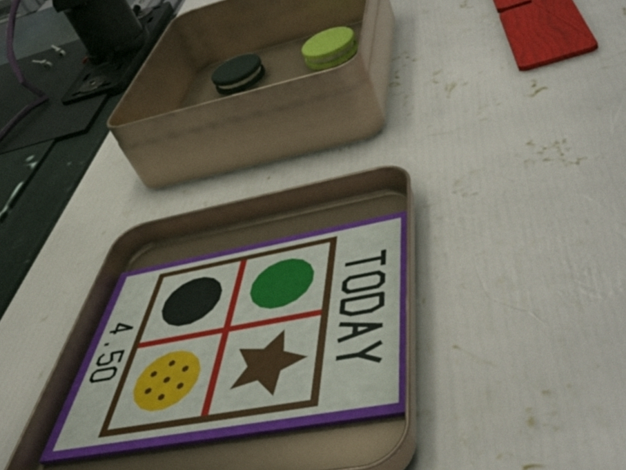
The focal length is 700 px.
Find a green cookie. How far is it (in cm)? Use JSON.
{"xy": [337, 43], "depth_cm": 54.4}
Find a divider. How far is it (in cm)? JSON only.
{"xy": [539, 26], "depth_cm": 47.9}
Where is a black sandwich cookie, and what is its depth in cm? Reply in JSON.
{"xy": [241, 69], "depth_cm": 57.0}
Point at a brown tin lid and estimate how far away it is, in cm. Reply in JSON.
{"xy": [214, 225], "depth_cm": 43.3}
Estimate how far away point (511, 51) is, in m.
0.476
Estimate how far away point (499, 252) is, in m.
0.339
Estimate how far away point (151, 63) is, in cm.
55.4
